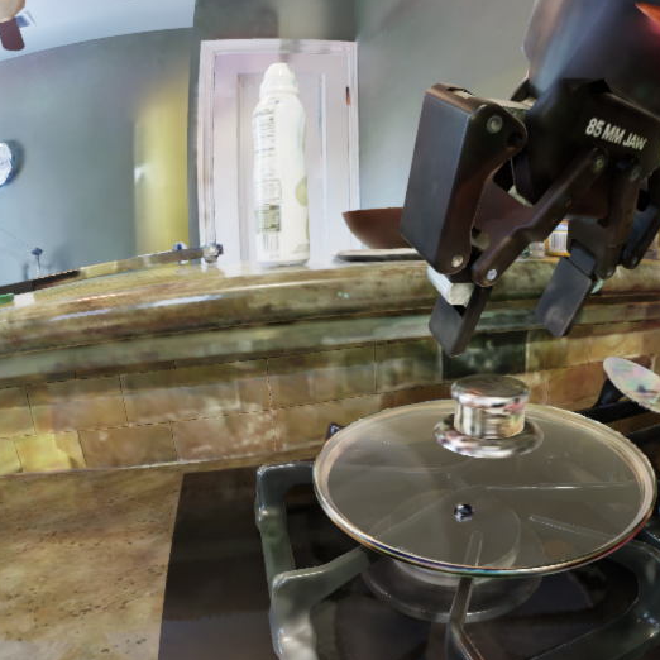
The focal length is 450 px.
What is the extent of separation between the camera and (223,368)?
39.7cm

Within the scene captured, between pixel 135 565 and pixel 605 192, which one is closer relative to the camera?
pixel 605 192

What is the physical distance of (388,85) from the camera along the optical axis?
1464 millimetres

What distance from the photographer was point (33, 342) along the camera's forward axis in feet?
0.998

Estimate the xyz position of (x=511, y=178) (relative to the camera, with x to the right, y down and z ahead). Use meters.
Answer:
(0.069, -0.060, 0.160)

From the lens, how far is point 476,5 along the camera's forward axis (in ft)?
2.751

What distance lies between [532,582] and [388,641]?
0.087 metres

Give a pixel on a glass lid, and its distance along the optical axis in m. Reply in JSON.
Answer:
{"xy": [403, 474], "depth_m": 0.204}

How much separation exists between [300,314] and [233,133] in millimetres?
1750

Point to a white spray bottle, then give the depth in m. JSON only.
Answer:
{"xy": [277, 127], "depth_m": 0.391}

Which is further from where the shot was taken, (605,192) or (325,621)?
(325,621)

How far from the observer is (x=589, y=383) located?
48.3 centimetres

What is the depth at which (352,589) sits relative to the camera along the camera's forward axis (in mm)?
224

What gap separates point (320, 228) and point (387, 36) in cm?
87.6

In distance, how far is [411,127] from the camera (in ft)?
4.270

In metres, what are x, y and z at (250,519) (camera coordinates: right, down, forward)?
(-0.059, 0.133, 0.301)

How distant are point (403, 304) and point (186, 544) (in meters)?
0.243

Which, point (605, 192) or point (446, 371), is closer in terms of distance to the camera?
point (605, 192)

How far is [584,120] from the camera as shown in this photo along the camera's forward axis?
0.122m
